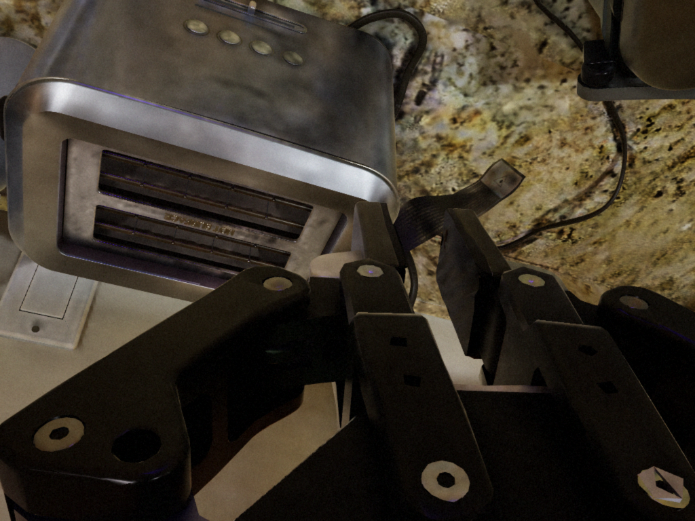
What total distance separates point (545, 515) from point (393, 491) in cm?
1.9

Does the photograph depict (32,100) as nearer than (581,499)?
No

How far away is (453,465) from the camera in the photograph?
0.07m

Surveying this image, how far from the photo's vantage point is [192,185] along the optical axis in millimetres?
485

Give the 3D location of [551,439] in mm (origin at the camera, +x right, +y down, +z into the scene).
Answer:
(28, 25, 88)

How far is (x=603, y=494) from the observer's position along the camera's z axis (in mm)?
75

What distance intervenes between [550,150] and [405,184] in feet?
0.50

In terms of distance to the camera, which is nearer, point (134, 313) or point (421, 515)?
point (421, 515)

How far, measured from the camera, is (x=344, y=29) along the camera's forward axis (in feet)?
1.72

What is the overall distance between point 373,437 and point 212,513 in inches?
17.74

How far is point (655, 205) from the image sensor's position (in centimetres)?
70.8

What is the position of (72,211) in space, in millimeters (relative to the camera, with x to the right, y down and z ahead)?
(-197, -35, 460)

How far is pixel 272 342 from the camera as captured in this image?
0.379ft

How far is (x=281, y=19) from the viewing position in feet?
1.63

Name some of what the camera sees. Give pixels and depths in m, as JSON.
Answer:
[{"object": "black power cord", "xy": [617, 123], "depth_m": 0.617}]

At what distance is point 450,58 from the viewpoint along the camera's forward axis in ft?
1.87

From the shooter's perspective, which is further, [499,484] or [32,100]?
[32,100]

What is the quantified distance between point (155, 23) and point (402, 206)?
252mm
